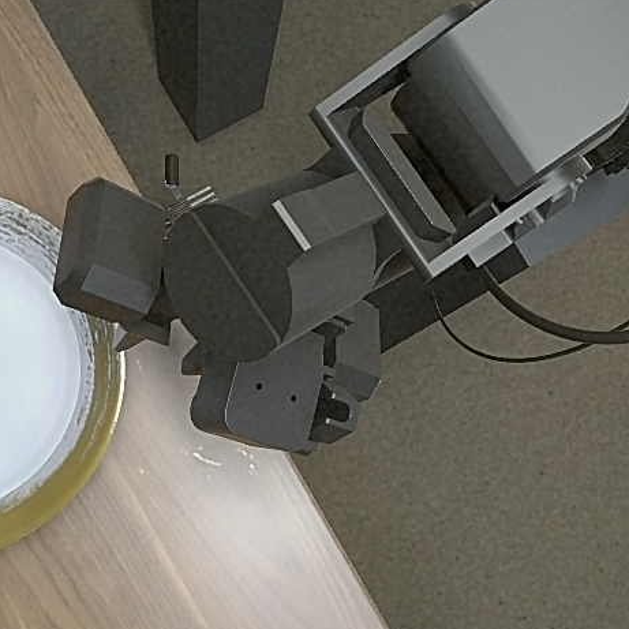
* **the spot at (268, 313) camera distance (cm):** 28.5
* **estimated depth of the spot at (485, 371) (cm):** 154.6
* **sensor-to-spot at (15, 172) distance (cm):** 61.1
* **the spot at (345, 124) range from camera (cm):** 31.5
* **the spot at (15, 172) distance from the spot at (176, 141) (cm):** 95.3
* **camera-to-spot at (3, 369) distance (cm):** 58.3
